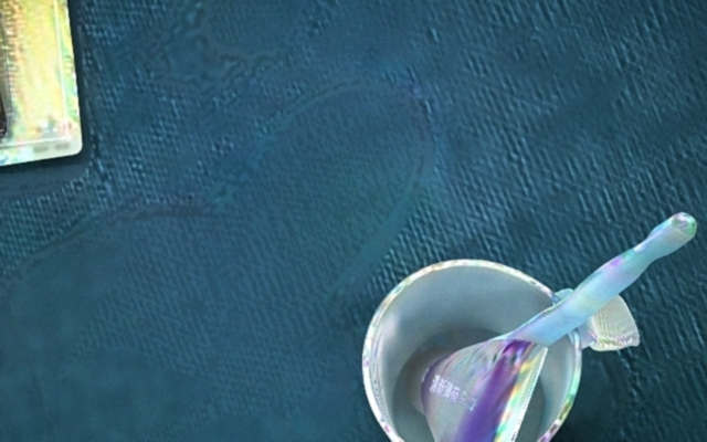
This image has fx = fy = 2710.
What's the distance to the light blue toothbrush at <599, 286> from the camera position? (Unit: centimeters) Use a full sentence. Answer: The light blue toothbrush at <599, 286> sits 98.9cm from the camera.
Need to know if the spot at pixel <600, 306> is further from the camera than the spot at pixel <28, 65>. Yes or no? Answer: no
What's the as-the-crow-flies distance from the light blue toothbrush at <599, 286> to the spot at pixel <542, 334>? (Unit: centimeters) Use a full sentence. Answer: Measured point to point, the light blue toothbrush at <599, 286> and the spot at pixel <542, 334> are 4.4cm apart.
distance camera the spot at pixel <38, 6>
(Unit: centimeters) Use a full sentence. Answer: From the look of it, the spot at pixel <38, 6> is 115.7cm from the camera.
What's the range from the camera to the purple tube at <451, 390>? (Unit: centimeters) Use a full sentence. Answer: The purple tube at <451, 390> lies at roughly 103.8cm from the camera.
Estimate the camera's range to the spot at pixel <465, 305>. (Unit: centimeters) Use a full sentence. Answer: The z-distance from the camera to the spot at pixel <465, 305> is 108.5cm.
